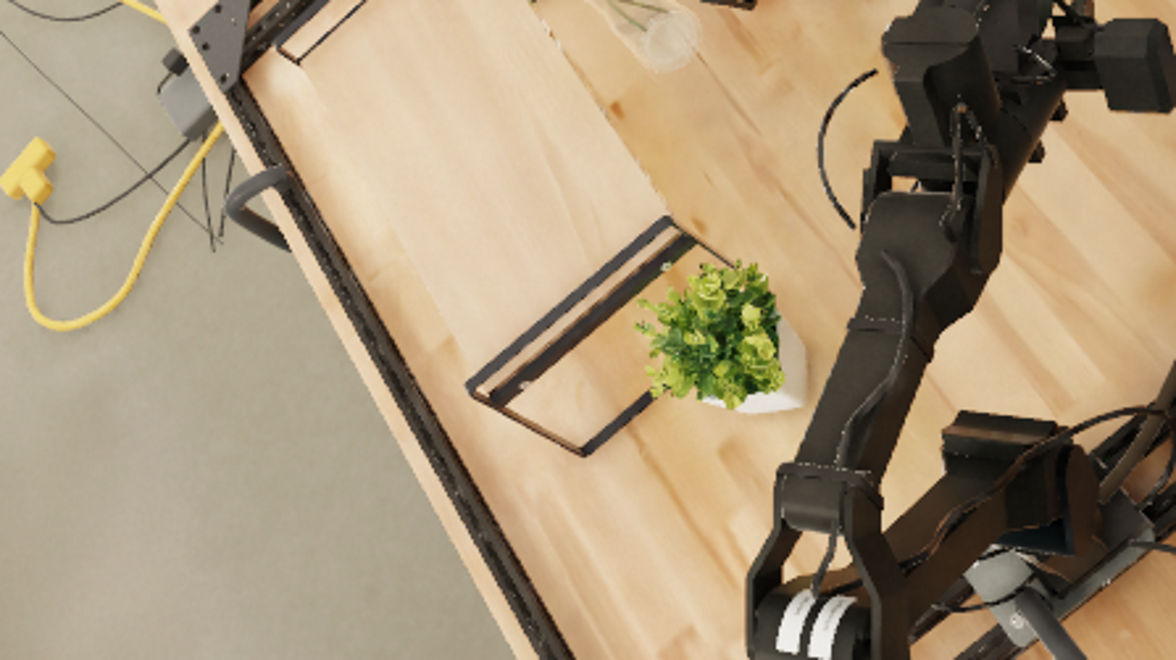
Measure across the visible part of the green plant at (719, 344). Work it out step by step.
Actual size ≈ 10.6 cm
Edges: (708, 263), (729, 409)
Size in the image = √((729 - 708)² + (409 - 263)²) = 148 px
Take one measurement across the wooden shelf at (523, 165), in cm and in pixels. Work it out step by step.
Actual size ≈ 19.6 cm
Edges: (402, 244), (606, 113)
Size in the image = √((606 - 402)² + (244 - 113)²) = 242 px
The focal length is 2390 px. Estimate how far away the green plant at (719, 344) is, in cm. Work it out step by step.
Distance = focal length × actual size / size in the image = 2390 × 10.6 / 148 = 171.2 cm
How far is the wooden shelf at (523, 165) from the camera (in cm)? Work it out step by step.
Distance = focal length × actual size / size in the image = 2390 × 19.6 / 242 = 193.6 cm
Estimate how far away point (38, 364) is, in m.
3.443
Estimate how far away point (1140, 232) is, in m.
1.690
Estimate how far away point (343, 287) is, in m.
2.074
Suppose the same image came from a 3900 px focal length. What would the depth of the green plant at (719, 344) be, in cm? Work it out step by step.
Distance = focal length × actual size / size in the image = 3900 × 10.6 / 148 = 279.3 cm
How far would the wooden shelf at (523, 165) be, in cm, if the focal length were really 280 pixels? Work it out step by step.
Distance = focal length × actual size / size in the image = 280 × 19.6 / 242 = 22.7 cm
